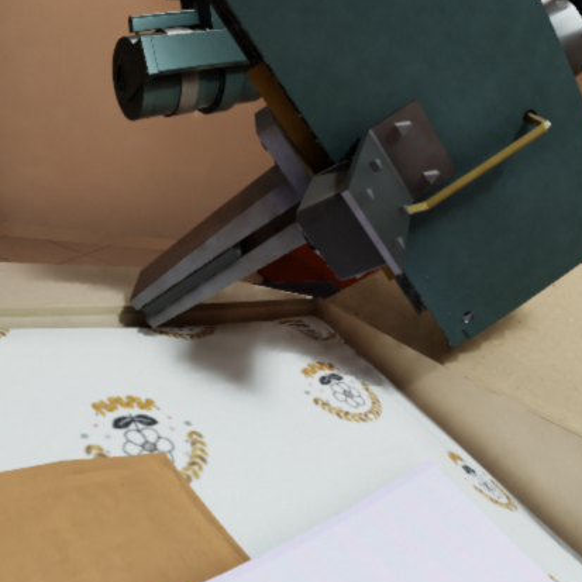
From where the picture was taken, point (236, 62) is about 327 mm away.
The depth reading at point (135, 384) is 163 mm.
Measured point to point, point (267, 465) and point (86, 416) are 54 mm apart.
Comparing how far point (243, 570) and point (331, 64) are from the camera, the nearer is point (243, 570).
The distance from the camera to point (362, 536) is 130 mm.
